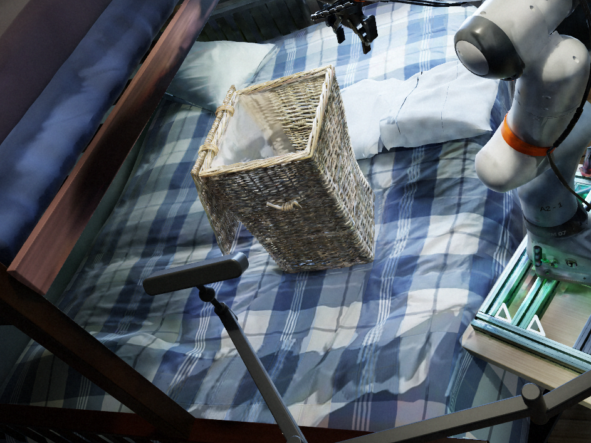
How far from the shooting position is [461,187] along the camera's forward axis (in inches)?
70.64

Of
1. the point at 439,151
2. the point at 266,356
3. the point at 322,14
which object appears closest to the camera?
the point at 322,14

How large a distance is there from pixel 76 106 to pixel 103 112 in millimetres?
80

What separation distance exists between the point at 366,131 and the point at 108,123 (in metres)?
0.99

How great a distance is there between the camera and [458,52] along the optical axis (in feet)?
3.09

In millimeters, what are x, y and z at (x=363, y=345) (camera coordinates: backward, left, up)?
(-1524, -175, -317)

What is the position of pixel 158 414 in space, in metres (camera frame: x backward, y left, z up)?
(-1.300, 0.300, -0.423)

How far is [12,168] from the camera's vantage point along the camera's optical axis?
105.6 centimetres

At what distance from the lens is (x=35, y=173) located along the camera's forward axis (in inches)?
42.55

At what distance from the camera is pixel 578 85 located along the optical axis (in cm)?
93.5

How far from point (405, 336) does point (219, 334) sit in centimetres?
58.6

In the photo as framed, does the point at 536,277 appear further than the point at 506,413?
Yes

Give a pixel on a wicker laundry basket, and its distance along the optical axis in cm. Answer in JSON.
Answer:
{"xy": [252, 143], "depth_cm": 172.8}

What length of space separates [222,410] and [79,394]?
54.1 centimetres

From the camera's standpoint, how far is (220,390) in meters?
1.62

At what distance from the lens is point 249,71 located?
2.75m

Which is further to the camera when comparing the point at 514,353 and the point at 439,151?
the point at 439,151

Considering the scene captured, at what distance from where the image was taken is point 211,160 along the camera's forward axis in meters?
1.55
